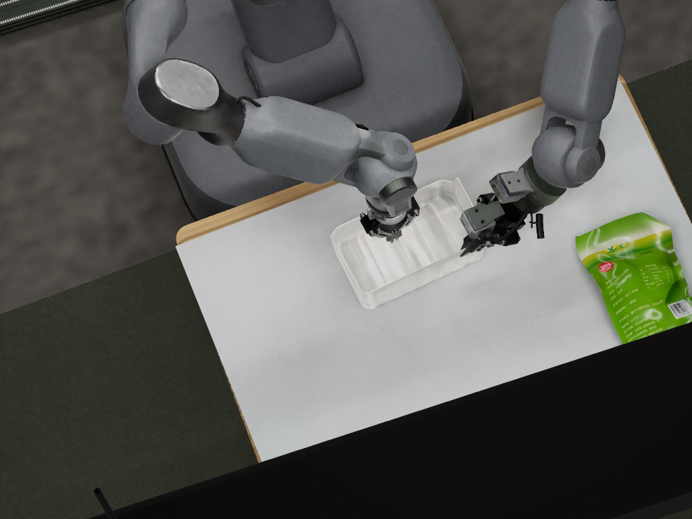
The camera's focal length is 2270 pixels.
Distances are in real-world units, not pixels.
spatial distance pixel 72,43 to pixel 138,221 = 1.4 feet
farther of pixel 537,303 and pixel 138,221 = pixel 138,221
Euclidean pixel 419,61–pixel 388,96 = 0.3 feet
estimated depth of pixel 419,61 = 14.0 feet
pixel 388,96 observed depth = 13.9 feet
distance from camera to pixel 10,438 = 14.1 feet
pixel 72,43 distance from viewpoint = 15.1 feet
